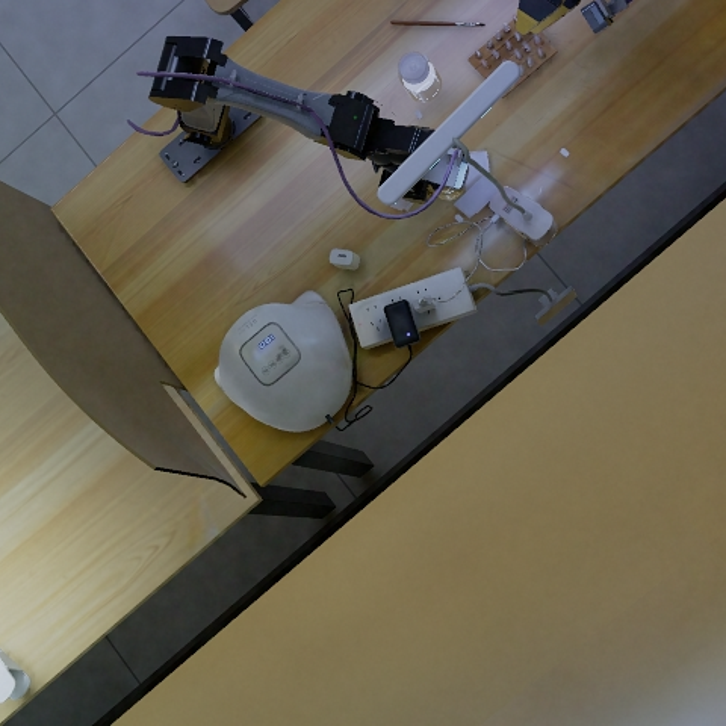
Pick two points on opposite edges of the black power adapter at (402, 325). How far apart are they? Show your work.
True span ~ 7.6 cm
Opposite edges: (395, 302), (410, 349)
Apparent span = sqrt((410 - 395)**2 + (349 - 302)**2) = 49 px
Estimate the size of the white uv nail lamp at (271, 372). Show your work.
True span ~ 21.3 cm
Opposite edges: (221, 388), (347, 348)
Apparent span = sqrt((347 - 221)**2 + (388 - 348)**2) = 132 px
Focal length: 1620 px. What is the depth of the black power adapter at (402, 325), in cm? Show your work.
Depth = focal length * true span / apparent span = 1620 * 7.6 / 49 = 251.3 cm
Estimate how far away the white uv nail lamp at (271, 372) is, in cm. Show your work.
Depth = focal length * true span / apparent span = 1620 * 21.3 / 132 = 261.4 cm
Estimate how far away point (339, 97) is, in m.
2.279
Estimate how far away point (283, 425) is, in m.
2.560
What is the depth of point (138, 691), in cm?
330.2
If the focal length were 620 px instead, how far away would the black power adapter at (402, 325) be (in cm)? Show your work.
Depth = focal length * true span / apparent span = 620 * 7.6 / 49 = 96.2 cm
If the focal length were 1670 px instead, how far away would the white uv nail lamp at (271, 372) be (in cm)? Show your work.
Depth = focal length * true span / apparent span = 1670 * 21.3 / 132 = 269.5 cm
